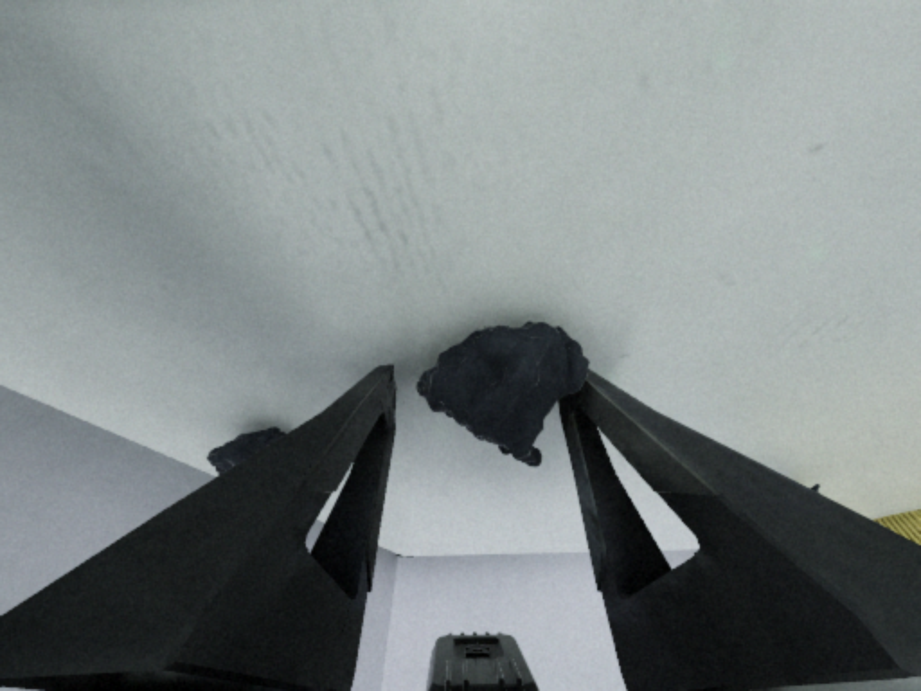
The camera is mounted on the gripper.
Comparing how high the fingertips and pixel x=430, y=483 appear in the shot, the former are higher.
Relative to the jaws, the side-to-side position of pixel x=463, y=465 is 5 mm left.
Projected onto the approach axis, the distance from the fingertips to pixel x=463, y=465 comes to 26 mm.
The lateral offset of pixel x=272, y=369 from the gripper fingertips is 81 mm left.
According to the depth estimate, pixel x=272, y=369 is 110 mm from the camera.
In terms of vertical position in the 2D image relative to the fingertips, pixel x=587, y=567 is further down.
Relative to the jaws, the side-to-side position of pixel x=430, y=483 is 29 mm left.
